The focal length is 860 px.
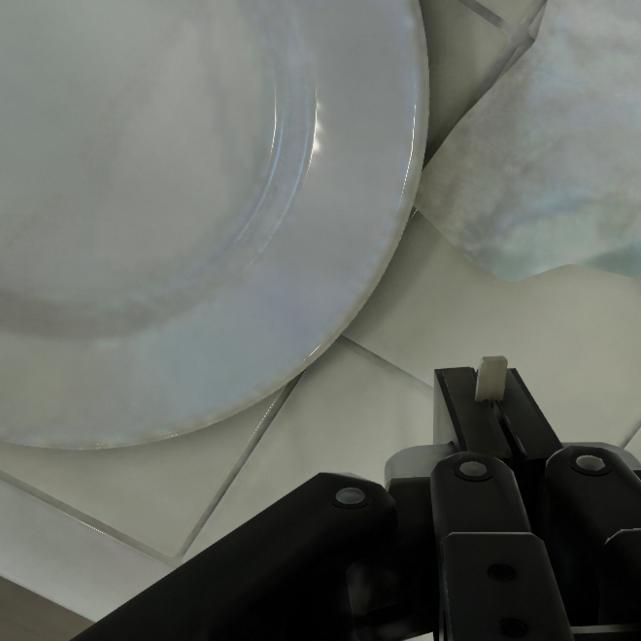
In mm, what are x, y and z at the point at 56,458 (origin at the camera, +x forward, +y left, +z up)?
(302, 92, -48)

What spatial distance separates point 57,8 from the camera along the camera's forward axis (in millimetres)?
249

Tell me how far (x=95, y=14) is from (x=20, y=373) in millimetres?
111

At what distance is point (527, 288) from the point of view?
0.939ft

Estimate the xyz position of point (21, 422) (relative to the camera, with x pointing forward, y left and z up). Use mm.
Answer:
(270, 93, -32)

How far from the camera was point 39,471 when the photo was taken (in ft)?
1.00

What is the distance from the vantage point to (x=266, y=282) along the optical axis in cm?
26.4

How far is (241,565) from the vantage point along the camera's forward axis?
10.4 centimetres

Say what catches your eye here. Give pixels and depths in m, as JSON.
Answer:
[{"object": "stirrer", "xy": [496, 368], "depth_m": 0.146}]

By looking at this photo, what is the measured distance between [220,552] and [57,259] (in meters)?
0.18

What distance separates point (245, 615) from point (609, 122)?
8.29 inches

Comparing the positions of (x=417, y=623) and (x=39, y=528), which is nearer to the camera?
(x=417, y=623)

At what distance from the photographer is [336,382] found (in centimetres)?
29.5

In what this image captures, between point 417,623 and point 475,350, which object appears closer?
point 417,623

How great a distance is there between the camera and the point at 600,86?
25.8 centimetres

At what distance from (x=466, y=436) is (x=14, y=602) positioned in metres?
1.43

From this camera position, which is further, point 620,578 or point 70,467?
point 70,467

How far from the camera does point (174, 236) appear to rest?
269mm
